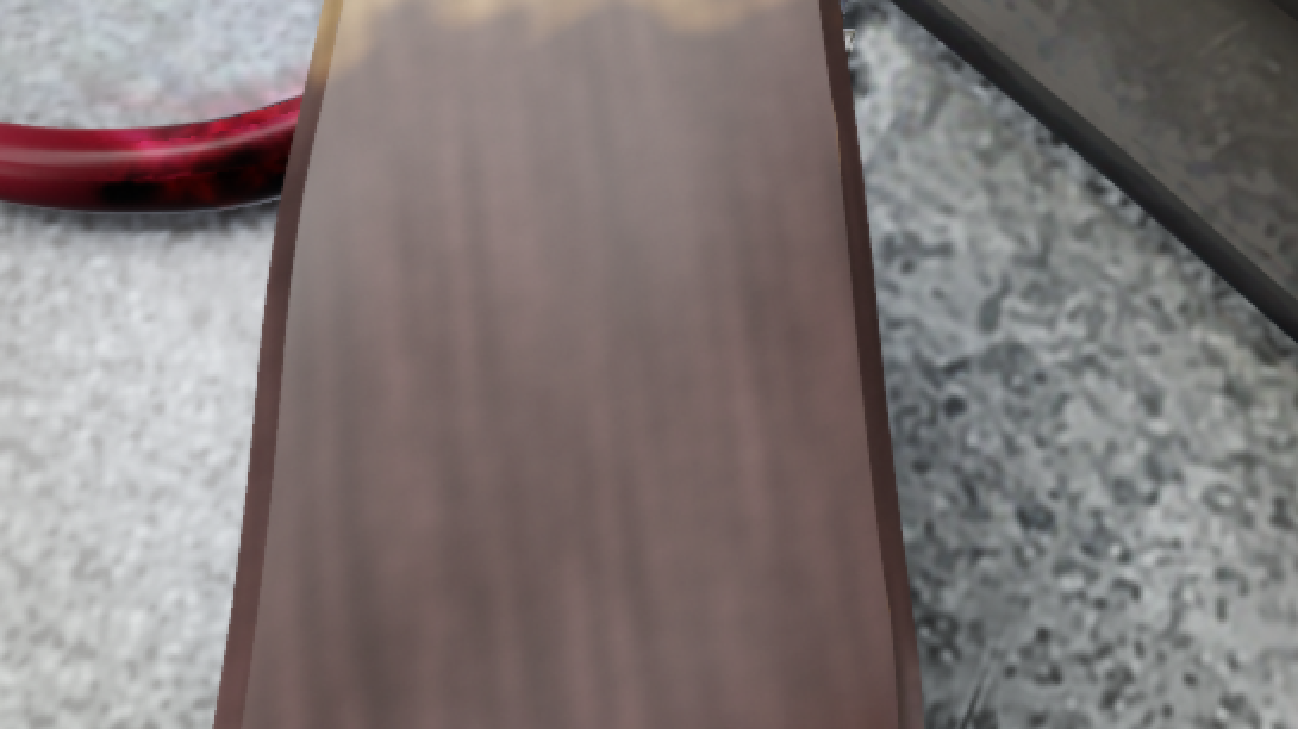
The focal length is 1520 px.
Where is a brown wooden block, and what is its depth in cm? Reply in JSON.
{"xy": [491, 425], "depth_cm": 14.9}
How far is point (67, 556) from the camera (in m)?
0.223
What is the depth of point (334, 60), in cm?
16.4
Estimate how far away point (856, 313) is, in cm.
15.3
